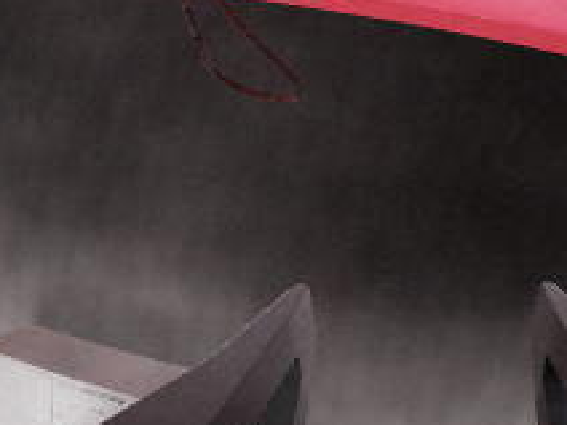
Q1. Quick one: the point at (300, 404) nearer the lens than the point at (73, 407)? True or false?
A1. true

Q2. Based on this photo, what's the distance between the point at (62, 423) and the point at (239, 418)? Use centimeters.
A2. 86.1 cm

Q3. Depth reading at the point at (86, 378)? Use centimeters.
A3. 82.5 cm

Q4. Please tell me the depth of the point at (62, 423) as seen from the camera. Use centimeters.
A4. 81.3 cm

